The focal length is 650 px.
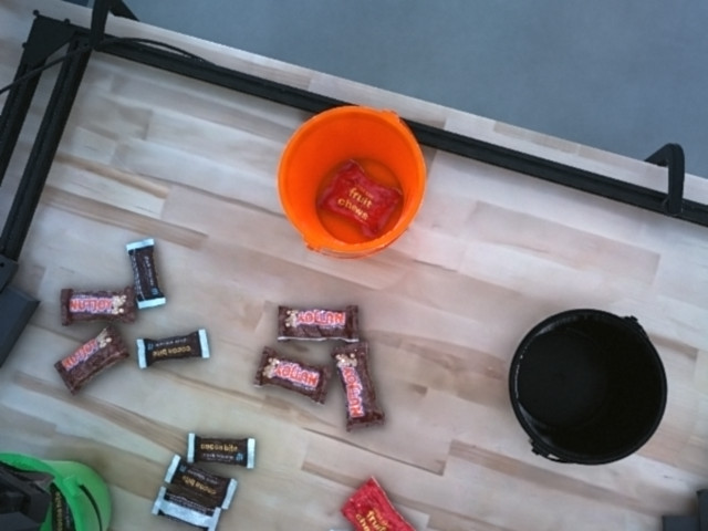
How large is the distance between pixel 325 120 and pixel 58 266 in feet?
1.281

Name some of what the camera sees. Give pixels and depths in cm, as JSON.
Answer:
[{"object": "brown candy bar", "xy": [303, 384], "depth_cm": 73.6}, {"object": "orange pumpkin bucket", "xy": [386, 163], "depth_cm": 76.0}, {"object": "black bucket", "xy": [574, 393], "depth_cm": 72.5}, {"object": "red candy bag", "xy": [353, 206], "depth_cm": 75.1}]

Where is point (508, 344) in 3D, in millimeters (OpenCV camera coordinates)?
(177, 91, 741)

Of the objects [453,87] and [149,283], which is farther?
[453,87]

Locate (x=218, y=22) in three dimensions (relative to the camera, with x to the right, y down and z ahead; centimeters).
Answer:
(-36.8, -65.9, 175.1)

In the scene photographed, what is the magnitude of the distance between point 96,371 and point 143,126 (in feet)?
0.998

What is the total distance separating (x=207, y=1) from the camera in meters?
1.761

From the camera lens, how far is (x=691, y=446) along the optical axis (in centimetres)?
71.2

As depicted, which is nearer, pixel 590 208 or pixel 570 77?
pixel 590 208

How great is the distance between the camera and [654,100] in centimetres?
163.0

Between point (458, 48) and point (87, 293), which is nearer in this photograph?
point (87, 293)

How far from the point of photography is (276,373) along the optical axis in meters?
0.740

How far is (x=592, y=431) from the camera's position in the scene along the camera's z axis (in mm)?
684

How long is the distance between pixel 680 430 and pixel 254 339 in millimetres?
492

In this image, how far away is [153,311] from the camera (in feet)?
2.559

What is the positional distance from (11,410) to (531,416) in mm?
617

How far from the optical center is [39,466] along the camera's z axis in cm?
64.2

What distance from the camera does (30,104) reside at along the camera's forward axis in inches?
32.33
